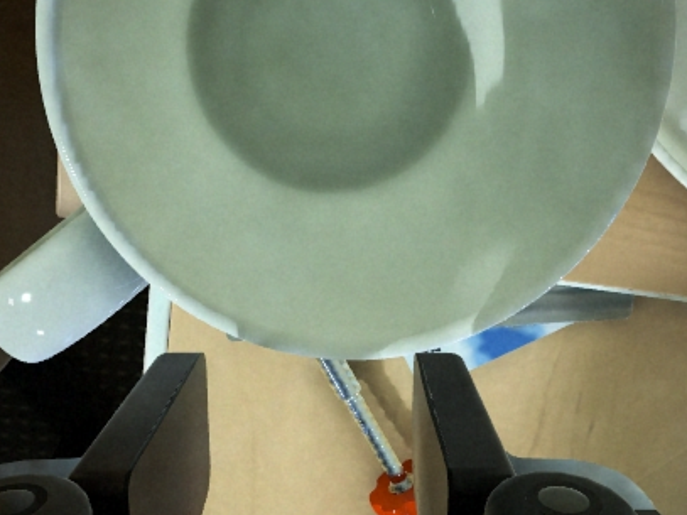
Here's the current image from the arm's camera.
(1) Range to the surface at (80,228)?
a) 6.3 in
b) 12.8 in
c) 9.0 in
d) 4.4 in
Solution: d
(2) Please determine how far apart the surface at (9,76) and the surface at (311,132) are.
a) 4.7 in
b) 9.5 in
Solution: b
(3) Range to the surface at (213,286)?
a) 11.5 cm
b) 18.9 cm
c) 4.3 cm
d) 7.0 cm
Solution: a
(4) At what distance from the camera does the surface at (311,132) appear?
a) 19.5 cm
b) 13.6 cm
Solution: a
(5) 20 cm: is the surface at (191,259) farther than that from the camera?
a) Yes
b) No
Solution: b
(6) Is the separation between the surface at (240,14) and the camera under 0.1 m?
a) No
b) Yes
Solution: a
